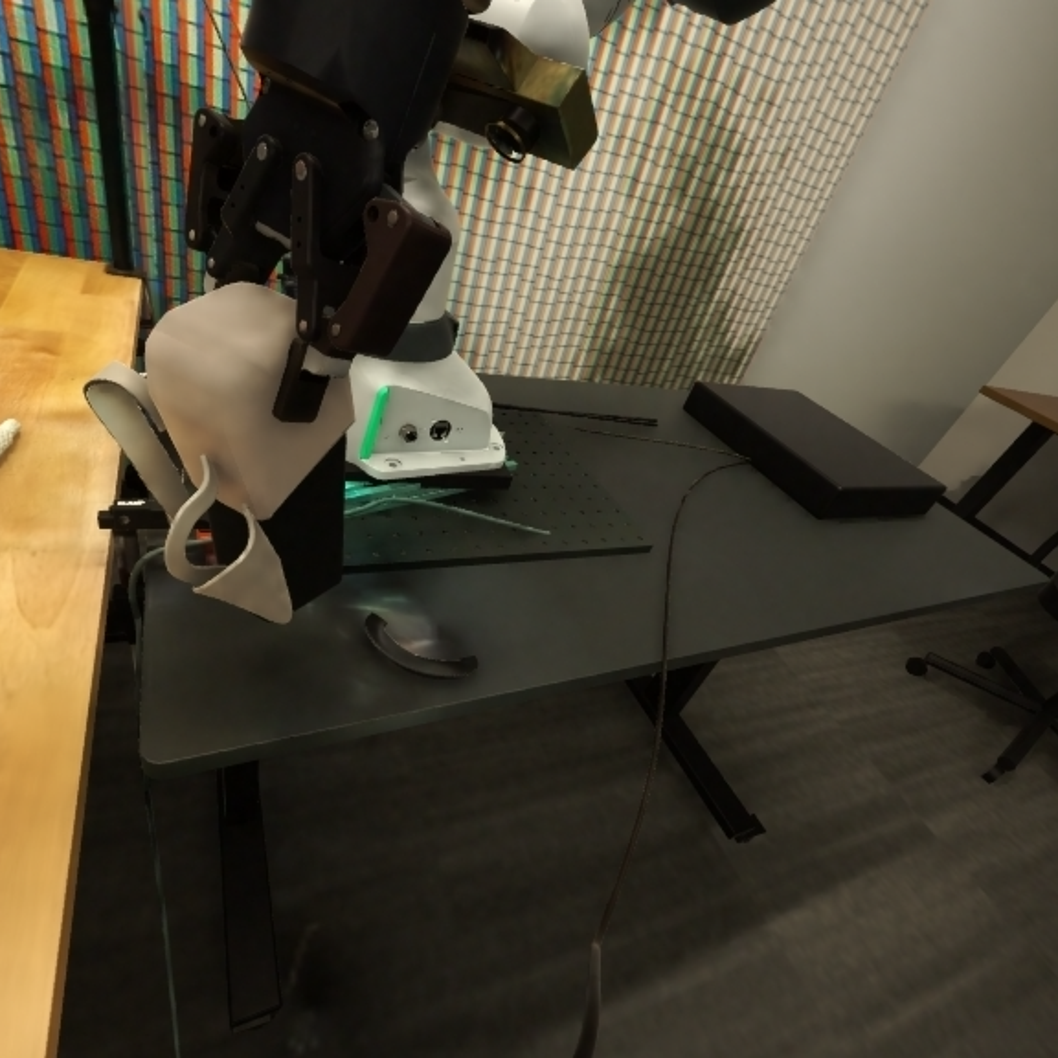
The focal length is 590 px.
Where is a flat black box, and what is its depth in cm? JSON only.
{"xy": [849, 476], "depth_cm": 85.1}
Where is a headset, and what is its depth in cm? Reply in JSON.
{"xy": [245, 335], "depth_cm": 24.7}
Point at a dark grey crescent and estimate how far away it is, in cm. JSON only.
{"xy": [436, 665], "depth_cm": 44.7}
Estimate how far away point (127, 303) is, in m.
0.840
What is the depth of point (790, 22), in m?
1.380
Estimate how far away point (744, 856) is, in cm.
123.4
